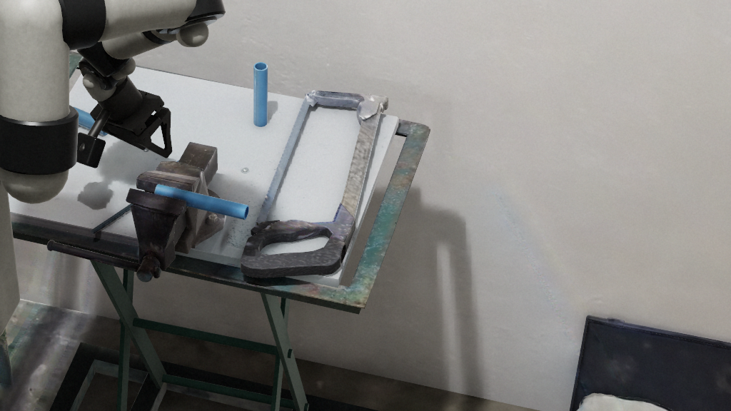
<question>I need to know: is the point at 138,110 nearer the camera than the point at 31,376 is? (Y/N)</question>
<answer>Y</answer>
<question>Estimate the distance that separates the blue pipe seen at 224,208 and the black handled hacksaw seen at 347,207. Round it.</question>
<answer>Somewhere around 0.2 meters.</answer>
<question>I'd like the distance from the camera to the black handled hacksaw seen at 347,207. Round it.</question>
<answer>It's roughly 2.6 meters from the lens.</answer>
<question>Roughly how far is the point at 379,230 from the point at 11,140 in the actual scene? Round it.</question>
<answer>That's roughly 0.8 meters.</answer>
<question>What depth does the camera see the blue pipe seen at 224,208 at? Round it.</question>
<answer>2.4 meters from the camera.</answer>
